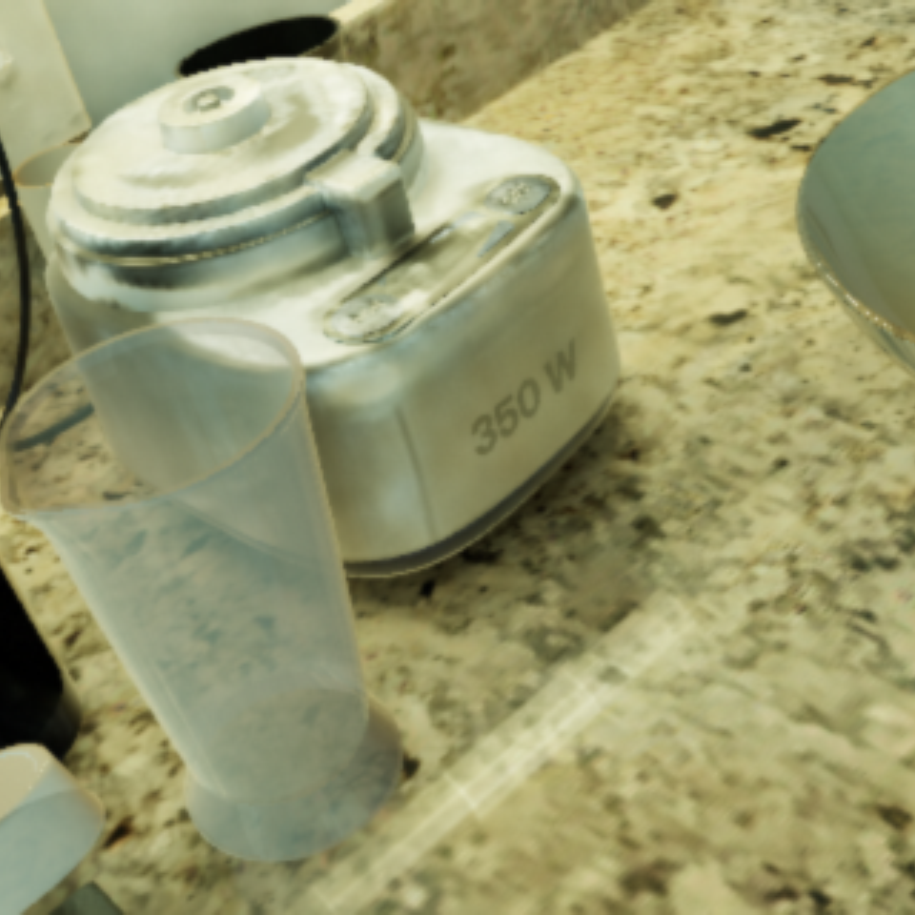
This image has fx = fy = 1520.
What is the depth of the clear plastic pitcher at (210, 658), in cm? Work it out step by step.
Actual size ≈ 20.2 cm
Edge pixels: (124, 332), (264, 860)
Size in the image = √((264 - 124)² + (860 - 332)²) = 546 px
Distance from the camera = focal length · actual size / size in the image = 1520 · 20.2 / 546 = 56.2 cm
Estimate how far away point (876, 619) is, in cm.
58.6
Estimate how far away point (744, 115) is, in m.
0.928
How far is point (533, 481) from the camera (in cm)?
66.6
